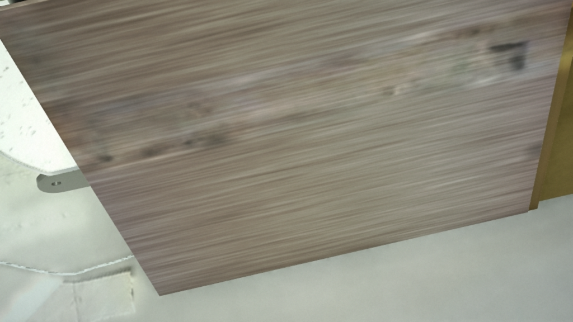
Could you tell me how far apart pixel (460, 174) and pixel (278, 147) really are?
1) 0.19 m
2) 0.35 m
Answer: 2)
What distance is there between pixel (56, 7) and pixel (133, 123)?
1) 0.30 m
2) 0.18 m
Answer: 1)
Between pixel (34, 177) and pixel (325, 268), how far is it?
1) 0.36 m
2) 0.52 m
Answer: 2)
Depth to pixel (133, 123), please.
1) 1.66 m
2) 0.80 m
Answer: 1)
From this vantage point, how far off is pixel (278, 147)?
1) 1.82 m
2) 0.90 m
Answer: 1)
Depth reading at pixel (34, 177)?
1) 3.63 m
2) 2.37 m
Answer: 2)
